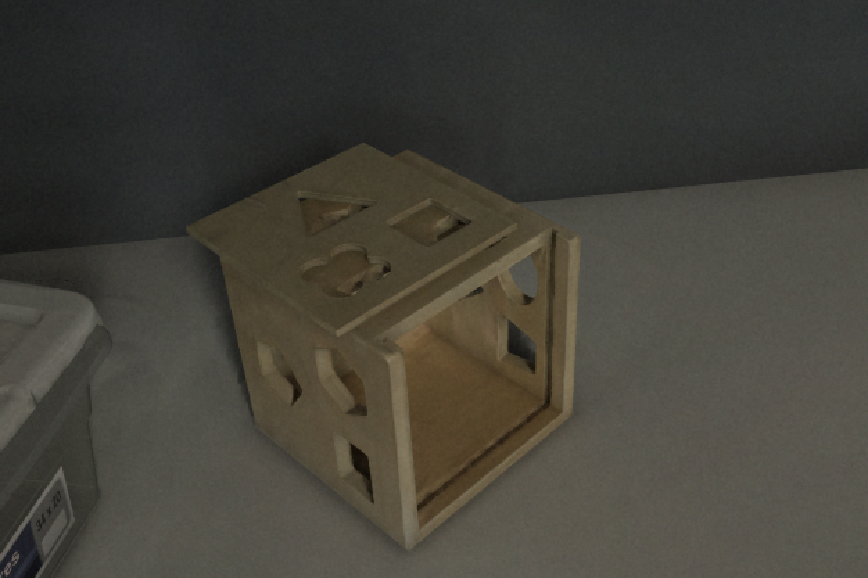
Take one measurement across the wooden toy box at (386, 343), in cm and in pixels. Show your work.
Real span ≈ 21.2 cm
Opposite edges: (271, 440), (540, 216)
Span in pixels = √((540 − 271)² + (440 − 216)²) = 350 px
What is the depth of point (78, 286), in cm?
71.4
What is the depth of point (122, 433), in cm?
59.6
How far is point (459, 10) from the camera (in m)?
0.71
